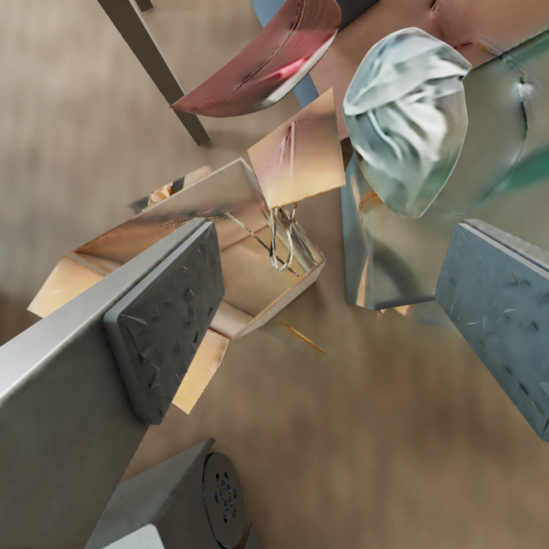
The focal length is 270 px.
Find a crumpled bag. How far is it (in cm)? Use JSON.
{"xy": [391, 133], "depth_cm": 31.7}
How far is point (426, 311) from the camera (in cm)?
74.6
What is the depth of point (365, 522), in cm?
69.9
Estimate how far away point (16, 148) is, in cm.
86.5
